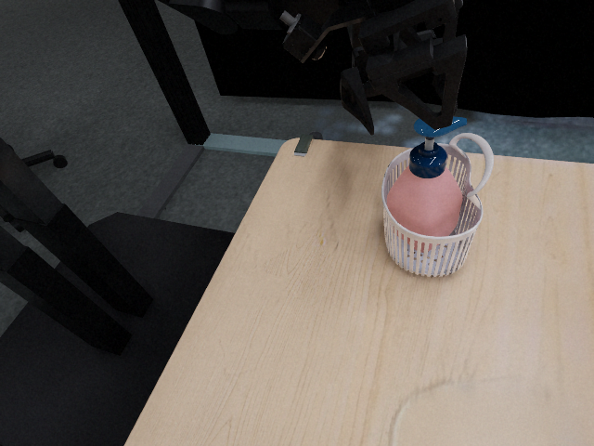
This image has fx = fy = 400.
* **the white basket located at 453,243 vs the point at 285,81 farther:** The point at 285,81.
* **the point at 561,207 vs the point at 27,335 farther:** The point at 27,335.
* **the point at 516,128 vs the point at 591,353 farther:** The point at 516,128.
* **the point at 482,18 range from camera:** 1228 mm.
* **Distance (the white basket located at 453,243, the point at 482,18):** 1047 mm.
* **depth of the point at 562,113:** 1313 mm.
